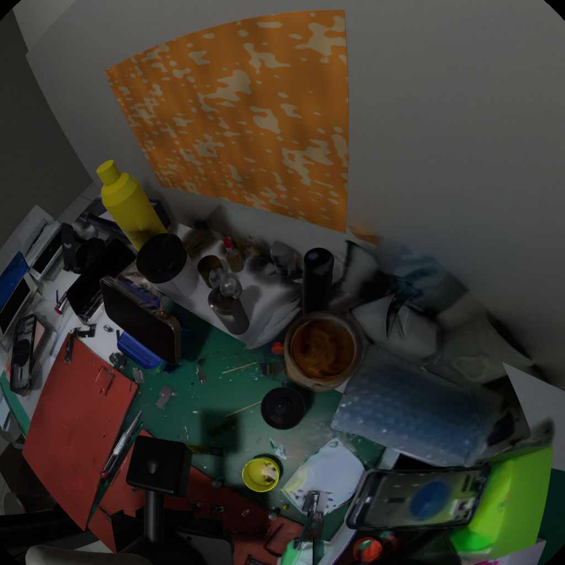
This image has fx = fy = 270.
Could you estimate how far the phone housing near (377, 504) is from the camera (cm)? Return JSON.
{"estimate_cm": 19.2}
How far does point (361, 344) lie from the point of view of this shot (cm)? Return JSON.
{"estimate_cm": 27.4}
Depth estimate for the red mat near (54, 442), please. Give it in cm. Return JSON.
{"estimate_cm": 25.8}
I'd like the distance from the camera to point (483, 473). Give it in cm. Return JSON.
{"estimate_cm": 18.6}
